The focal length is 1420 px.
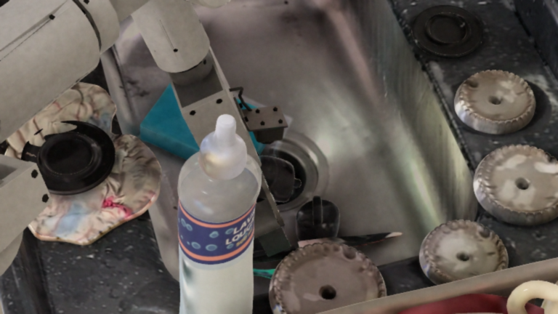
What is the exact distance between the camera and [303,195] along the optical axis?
4.573 ft

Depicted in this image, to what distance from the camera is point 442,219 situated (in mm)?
1325

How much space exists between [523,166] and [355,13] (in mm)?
312

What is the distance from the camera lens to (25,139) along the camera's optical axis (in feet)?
4.044

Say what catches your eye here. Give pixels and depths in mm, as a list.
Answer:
- small black disc [443, 36]: 1333 mm

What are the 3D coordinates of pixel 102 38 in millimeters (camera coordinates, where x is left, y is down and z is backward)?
(120, -81, -965)

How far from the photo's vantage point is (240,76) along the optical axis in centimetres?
148.1

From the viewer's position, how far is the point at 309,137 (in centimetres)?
143.5

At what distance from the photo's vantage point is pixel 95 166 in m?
1.217

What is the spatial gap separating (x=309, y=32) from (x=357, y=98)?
109mm

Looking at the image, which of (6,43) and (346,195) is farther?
(346,195)

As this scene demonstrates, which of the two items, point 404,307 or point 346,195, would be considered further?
point 346,195

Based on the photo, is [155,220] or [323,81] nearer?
[155,220]

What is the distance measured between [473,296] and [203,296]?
0.198m

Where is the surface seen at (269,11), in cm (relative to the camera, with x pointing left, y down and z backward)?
(1.1, -15.7, -152.4)

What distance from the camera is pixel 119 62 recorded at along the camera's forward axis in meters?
1.477

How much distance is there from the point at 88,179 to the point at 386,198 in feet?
1.039

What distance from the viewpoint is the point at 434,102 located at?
130.0 cm
